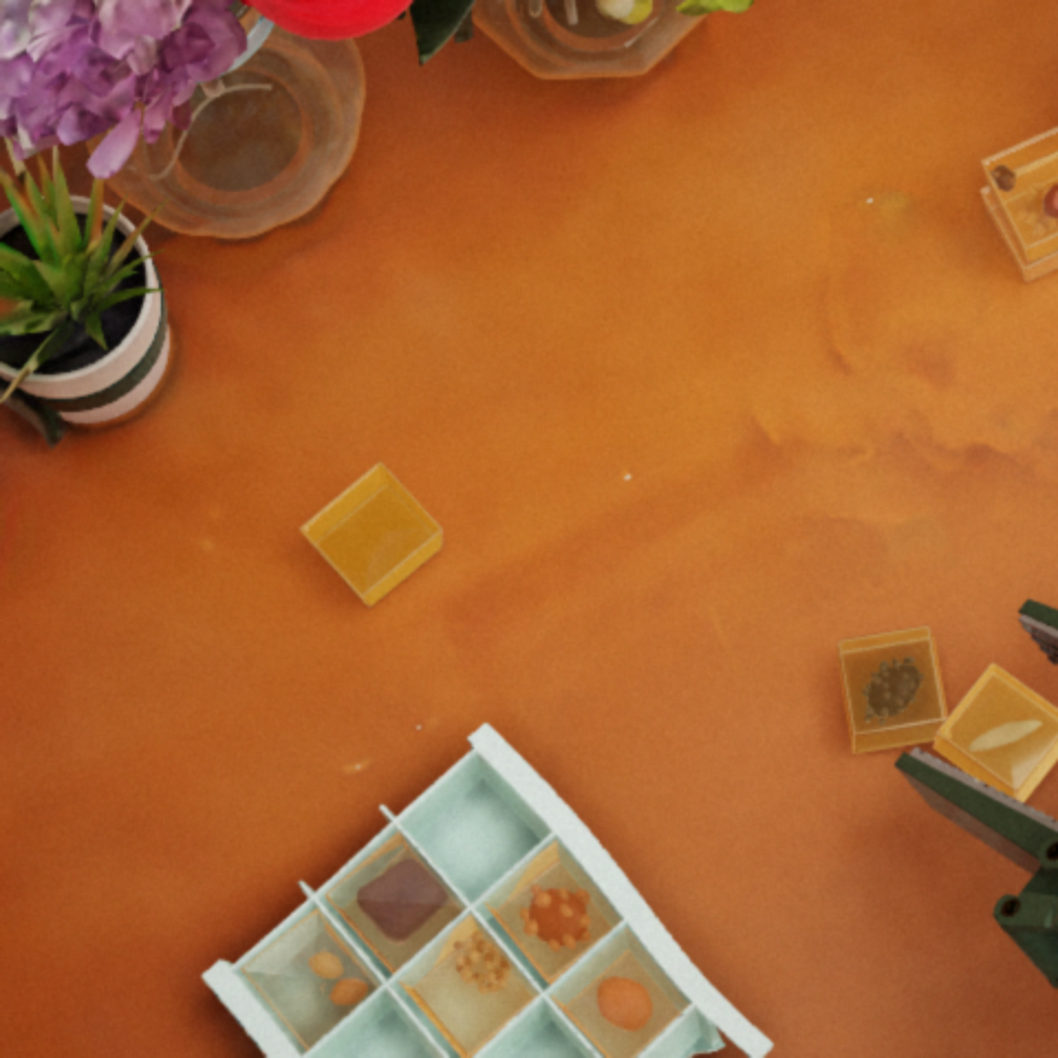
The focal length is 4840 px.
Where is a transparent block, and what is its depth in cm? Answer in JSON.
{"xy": [988, 724], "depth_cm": 140.2}
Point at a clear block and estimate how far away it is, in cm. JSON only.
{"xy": [624, 979], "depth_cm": 138.1}
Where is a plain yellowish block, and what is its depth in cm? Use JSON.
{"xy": [364, 530], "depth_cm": 143.3}
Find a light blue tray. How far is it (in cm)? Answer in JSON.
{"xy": [463, 812], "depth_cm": 141.4}
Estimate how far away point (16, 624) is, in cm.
144.6
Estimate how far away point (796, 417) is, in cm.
145.3
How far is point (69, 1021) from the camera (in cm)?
140.6
